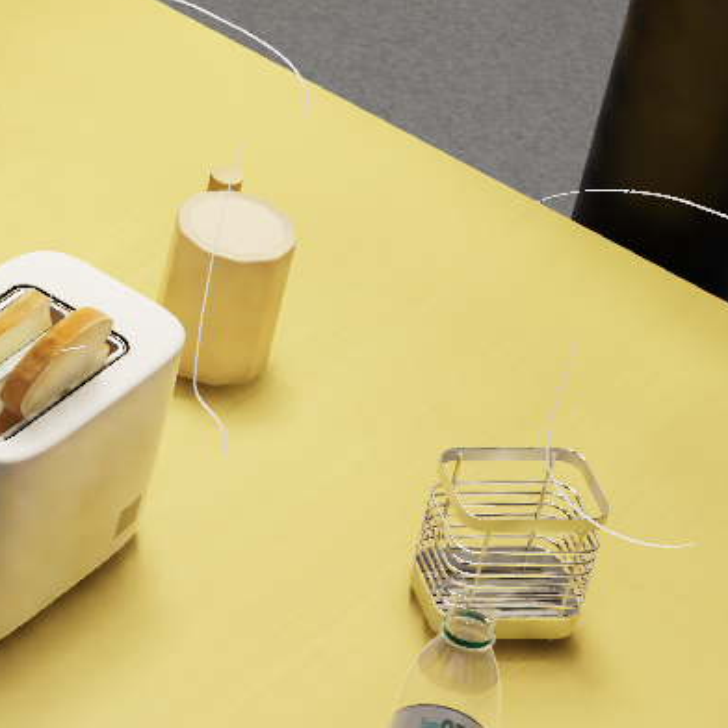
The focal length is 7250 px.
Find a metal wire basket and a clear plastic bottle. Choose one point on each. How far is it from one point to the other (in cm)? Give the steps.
Metal wire basket: pixel (543, 611), depth ≈ 465.9 cm
Clear plastic bottle: pixel (444, 665), depth ≈ 428.6 cm
Difference across the image ≈ 9.5 cm
Depth difference = 465.9 - 428.6 = 37.3 cm
Total distance = √(difference across the image² + depth difference²) = √(9.5² + 37.3²) = 38.5 cm
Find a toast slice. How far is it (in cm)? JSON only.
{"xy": [39, 372], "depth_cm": 444.9}
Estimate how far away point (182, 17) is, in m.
5.185
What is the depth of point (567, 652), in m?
4.640
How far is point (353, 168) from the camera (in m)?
5.061
